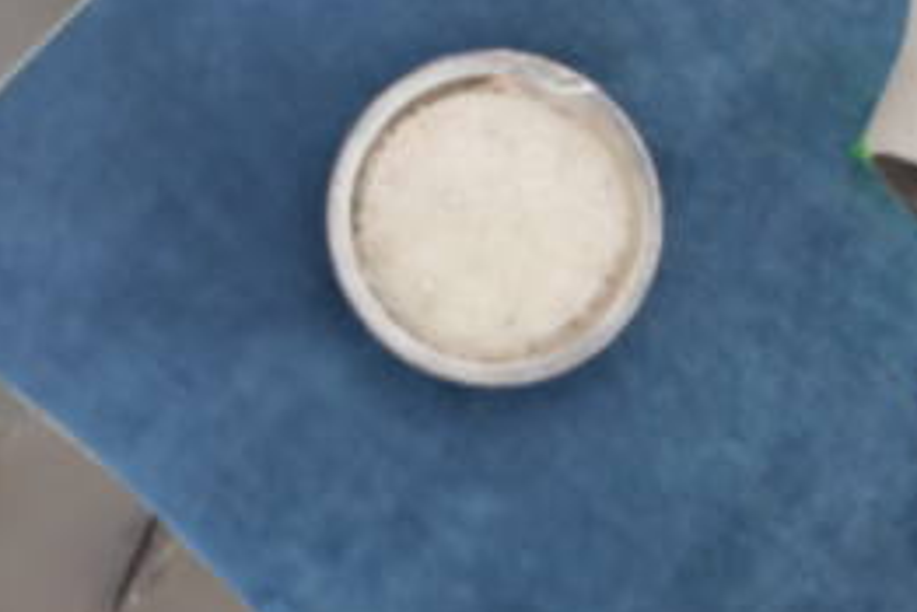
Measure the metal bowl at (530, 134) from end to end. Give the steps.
Actual span: about 13.5 cm
Opposite edges: (493, 49), (493, 387)
Span in pixels = 387 - 49 = 338 px
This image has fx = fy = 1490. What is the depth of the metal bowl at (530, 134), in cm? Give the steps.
Distance from the camera = focal length * actual span / span in pixels = 1490 * 13.5 / 338 = 59.5 cm
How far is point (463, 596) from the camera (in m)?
0.606
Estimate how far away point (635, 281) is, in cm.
59.6
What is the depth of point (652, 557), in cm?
62.2
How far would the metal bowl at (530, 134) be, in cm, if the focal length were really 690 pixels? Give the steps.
Distance from the camera = focal length * actual span / span in pixels = 690 * 13.5 / 338 = 27.6 cm
